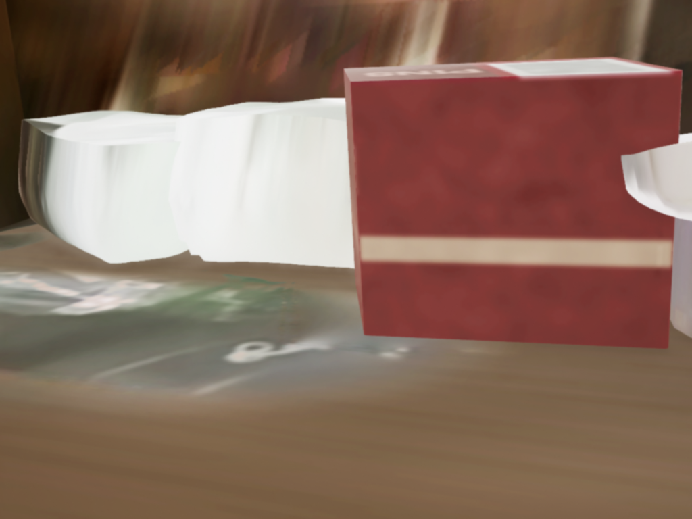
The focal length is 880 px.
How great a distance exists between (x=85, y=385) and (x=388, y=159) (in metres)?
0.08

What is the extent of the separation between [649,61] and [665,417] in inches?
5.41

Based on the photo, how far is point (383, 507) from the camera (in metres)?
0.14

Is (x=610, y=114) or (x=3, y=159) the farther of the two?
(x=3, y=159)

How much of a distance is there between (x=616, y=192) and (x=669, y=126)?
1.7 centimetres

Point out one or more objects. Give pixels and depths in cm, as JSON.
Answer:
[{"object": "tissue", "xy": [66, 174], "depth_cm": 28.1}, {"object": "red small box", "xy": [511, 173], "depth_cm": 19.0}]

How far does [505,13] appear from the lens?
275 millimetres

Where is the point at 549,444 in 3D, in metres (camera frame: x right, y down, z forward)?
(0.036, 0.033, 0.156)

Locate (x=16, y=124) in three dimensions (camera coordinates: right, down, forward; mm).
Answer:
(-131, -54, 350)

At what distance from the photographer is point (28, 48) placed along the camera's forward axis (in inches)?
13.52

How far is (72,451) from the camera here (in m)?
0.16

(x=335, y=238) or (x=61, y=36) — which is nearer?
(x=335, y=238)

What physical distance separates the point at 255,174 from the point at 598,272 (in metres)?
0.11

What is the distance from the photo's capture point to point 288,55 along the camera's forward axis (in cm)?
30.5

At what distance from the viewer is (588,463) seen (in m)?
0.15

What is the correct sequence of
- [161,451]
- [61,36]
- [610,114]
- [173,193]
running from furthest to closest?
[61,36] → [173,193] → [610,114] → [161,451]

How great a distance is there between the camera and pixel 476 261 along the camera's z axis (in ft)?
0.65

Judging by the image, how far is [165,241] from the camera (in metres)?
0.28
